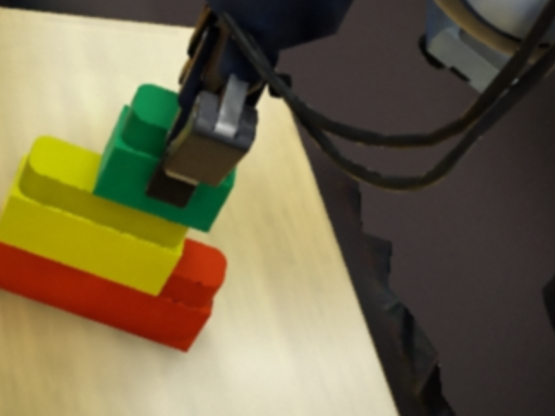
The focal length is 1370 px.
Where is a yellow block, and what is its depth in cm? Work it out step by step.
Location: (141, 256)
Edge pixels: (11, 183), (183, 244)
Size in the image = sqrt((183 - 11)^2 + (244 - 183)^2) = 182 px
Physical size ≈ 9.5 cm
Distance = focal length * physical size / size in the image = 1370 * 9.5 / 182 = 71.5 cm
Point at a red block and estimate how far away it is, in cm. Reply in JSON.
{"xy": [36, 277], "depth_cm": 74.5}
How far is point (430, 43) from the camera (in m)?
0.56
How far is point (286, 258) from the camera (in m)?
0.85
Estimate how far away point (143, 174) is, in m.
0.68
